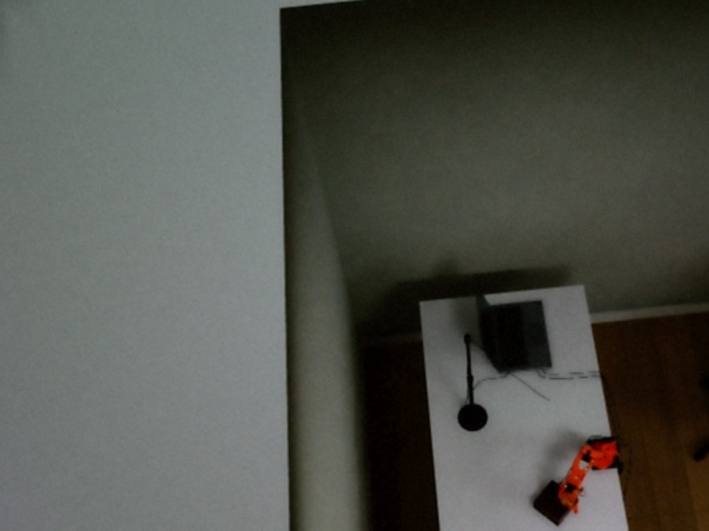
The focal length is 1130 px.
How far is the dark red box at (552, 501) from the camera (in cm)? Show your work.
Real span ~ 13.5 cm
Edges: (541, 492), (567, 514)
Span in the image = sqrt((567 - 541)**2 + (514 - 492)**2) = 34 px
Depth = focal length * real span / span in the image = 1130 * 13.5 / 34 = 448.7 cm
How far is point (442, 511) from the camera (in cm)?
431.9
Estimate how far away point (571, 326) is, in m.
4.704
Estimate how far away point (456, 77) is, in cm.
396.6
